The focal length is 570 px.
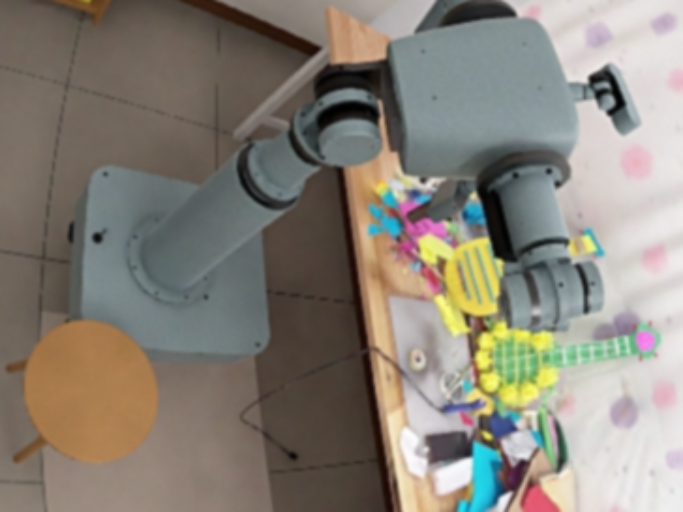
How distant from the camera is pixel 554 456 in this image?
1495 millimetres

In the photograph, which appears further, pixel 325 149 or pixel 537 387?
pixel 537 387

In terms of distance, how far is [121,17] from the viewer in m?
2.10

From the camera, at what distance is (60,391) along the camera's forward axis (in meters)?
1.10

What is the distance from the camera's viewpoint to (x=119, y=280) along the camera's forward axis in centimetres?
138.4

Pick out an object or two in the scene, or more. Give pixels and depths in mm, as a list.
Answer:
- grey cutting mat (434, 340): 1500 mm
- green guitar (516, 357): 1546 mm

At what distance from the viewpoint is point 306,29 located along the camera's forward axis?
265.3 centimetres

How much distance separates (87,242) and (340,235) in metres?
1.32

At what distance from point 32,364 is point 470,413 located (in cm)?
110.6

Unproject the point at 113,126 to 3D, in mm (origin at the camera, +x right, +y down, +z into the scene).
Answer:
(-837, -462, 1926)

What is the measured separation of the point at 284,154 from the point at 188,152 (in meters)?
1.20

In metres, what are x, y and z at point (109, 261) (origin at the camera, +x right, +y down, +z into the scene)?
(-0.597, 0.016, 1.383)

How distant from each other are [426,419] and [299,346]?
0.86 metres

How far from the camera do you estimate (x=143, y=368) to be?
1.25m

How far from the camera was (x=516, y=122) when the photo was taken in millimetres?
859

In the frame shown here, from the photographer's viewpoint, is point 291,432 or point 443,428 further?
point 291,432

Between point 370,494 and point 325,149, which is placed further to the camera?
point 370,494

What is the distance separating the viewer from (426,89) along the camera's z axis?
2.909 feet
